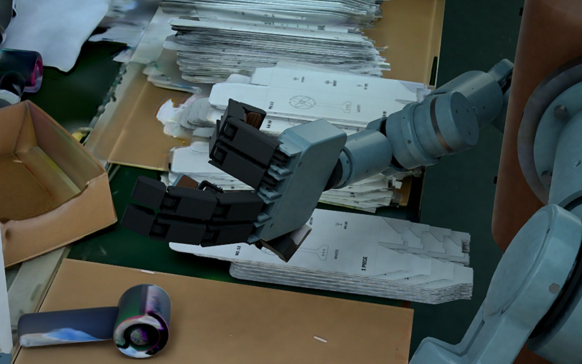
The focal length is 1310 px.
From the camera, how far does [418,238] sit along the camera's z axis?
5.046 feet

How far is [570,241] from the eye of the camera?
83.5cm

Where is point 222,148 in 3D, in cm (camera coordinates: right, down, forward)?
(-6.2, -3.0, 117.7)

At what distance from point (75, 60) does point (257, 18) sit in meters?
0.27

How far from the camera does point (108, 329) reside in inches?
53.80

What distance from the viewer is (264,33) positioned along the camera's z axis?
5.793ft

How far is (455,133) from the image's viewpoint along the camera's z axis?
1.34 m

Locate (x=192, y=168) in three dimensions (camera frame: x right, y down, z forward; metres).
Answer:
(-0.123, -0.017, 1.647)

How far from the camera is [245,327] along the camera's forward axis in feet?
4.69

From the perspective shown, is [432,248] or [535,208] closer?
[535,208]

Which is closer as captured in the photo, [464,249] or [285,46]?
[464,249]

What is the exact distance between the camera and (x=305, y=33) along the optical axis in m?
1.80

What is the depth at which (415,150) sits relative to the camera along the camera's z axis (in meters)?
1.36

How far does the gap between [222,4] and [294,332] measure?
58.4 centimetres

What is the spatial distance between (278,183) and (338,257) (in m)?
0.33

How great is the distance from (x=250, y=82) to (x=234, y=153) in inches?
21.27

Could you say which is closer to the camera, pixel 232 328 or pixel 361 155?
pixel 361 155
